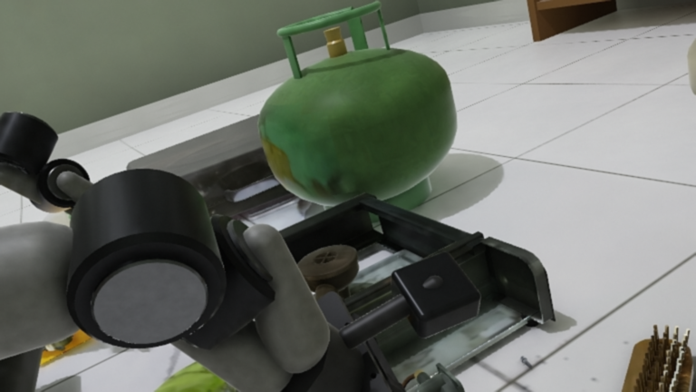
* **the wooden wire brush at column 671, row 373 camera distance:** 44cm
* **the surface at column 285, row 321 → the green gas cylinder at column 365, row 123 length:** 50cm
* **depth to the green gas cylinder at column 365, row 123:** 78cm
